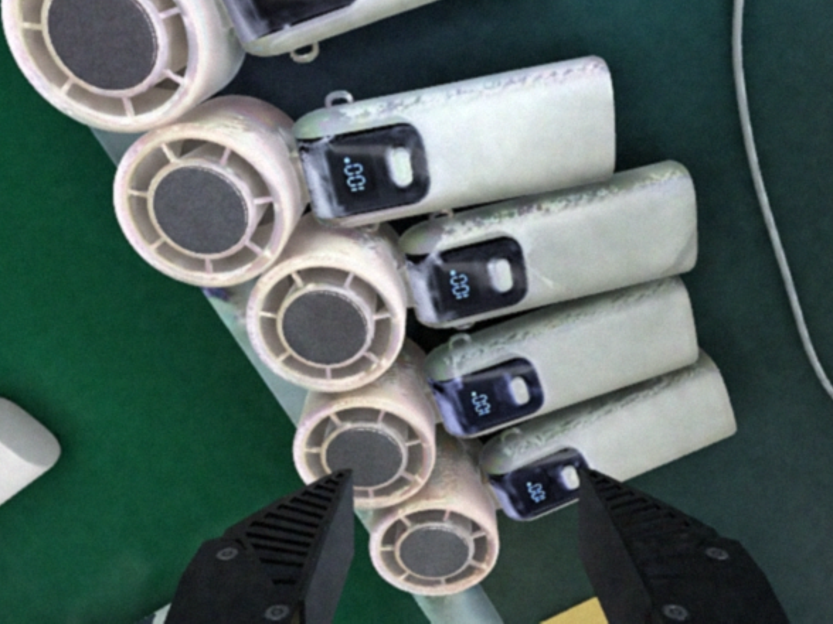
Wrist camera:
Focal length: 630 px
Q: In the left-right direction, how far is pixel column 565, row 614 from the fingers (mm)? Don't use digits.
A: Right sixty-two millimetres.
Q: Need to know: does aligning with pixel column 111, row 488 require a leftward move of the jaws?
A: Yes.
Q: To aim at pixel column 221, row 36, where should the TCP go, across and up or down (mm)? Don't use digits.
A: Left seventy-five millimetres, up one hundred forty-five millimetres.
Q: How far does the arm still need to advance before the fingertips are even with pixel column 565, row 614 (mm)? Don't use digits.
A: One hundred forty-seven millimetres.
